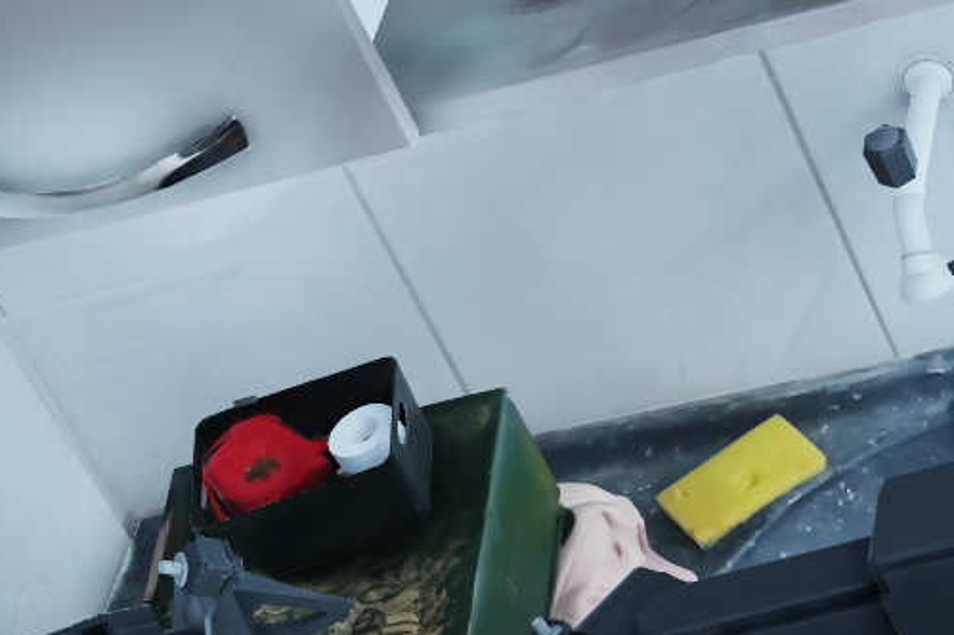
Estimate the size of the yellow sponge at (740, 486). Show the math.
Actual size ≈ 11.2 cm
Edge pixels: (680, 527), (809, 441)
Size in pixels = √((809 - 680)² + (527 - 441)²) = 155 px
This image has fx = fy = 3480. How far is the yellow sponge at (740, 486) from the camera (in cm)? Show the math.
Distance = focal length · actual size / size in pixels = 3480 · 11.2 / 155 = 251.5 cm
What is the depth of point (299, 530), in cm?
226.7
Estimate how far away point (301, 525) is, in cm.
226.3
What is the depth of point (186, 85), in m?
2.113
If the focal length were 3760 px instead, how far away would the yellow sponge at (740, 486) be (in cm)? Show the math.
Distance = focal length · actual size / size in pixels = 3760 · 11.2 / 155 = 271.7 cm
